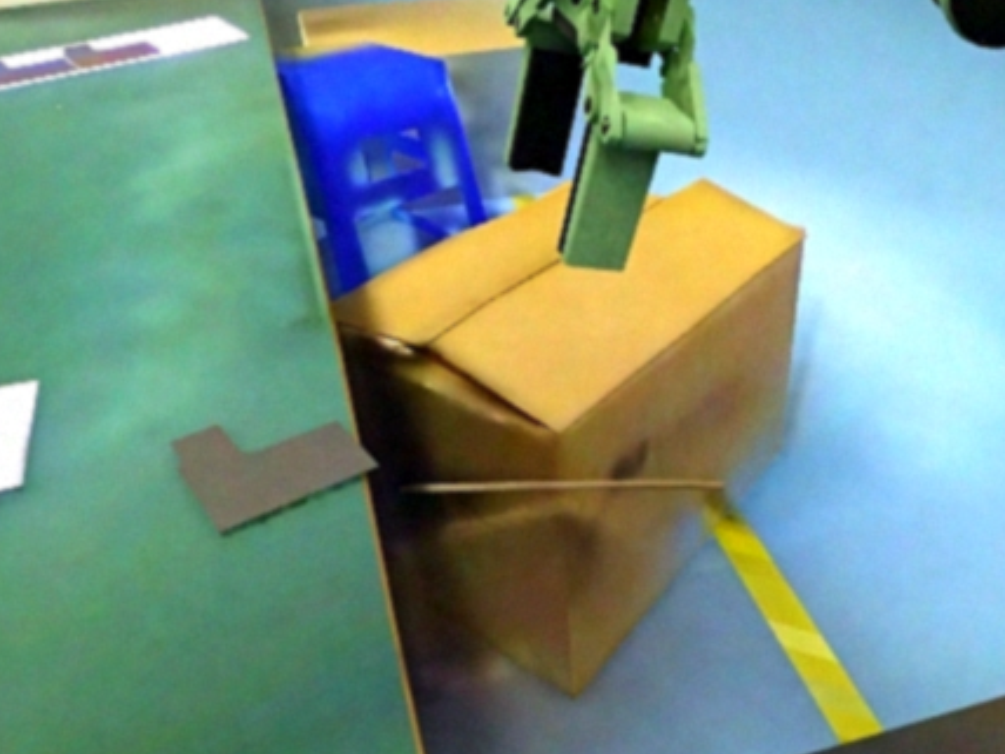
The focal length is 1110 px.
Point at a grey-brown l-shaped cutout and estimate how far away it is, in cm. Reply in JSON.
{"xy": [221, 466], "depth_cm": 44.8}
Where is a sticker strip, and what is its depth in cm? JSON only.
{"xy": [48, 64], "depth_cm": 88.9}
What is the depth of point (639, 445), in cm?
136.2
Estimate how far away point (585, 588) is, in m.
1.33
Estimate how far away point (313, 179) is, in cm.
203.7
